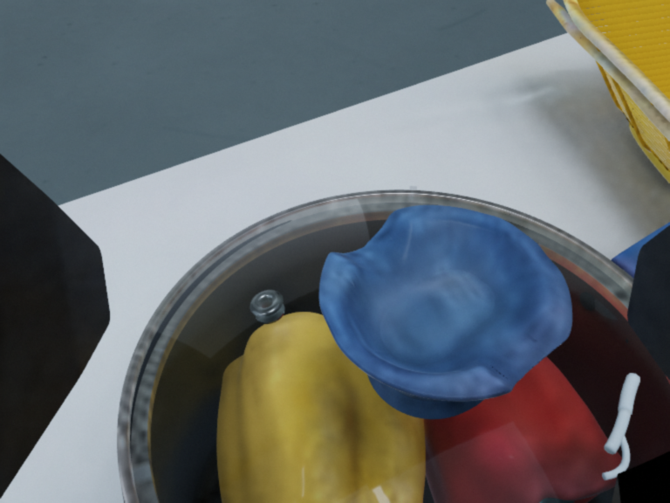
From where the picture was taken, the spot at pixel (149, 119) is about 168 centimetres away.
Comparing the spot at pixel (331, 21) and the spot at pixel (656, 31), the more distant object is the spot at pixel (331, 21).
Measured from the camera, the spot at pixel (660, 202) is 40 centimetres away.
The distance between the lens and the spot at pixel (347, 122) is 45 centimetres.
The camera is separated from the spot at pixel (625, 137) by 44 centimetres.
The depth of the spot at pixel (43, 345) is 8 centimetres.
